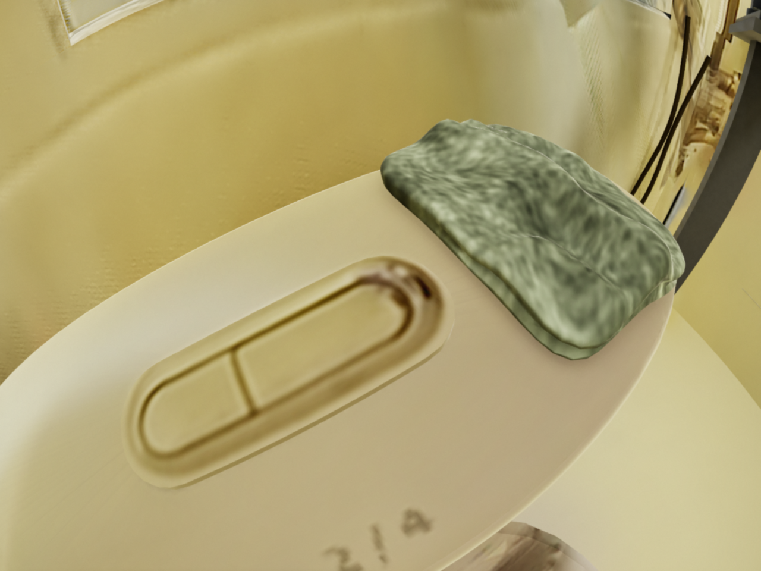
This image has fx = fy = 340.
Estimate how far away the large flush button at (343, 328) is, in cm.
10.5
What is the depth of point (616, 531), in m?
0.610
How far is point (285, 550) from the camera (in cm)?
6.4
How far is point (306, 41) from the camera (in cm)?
20.0
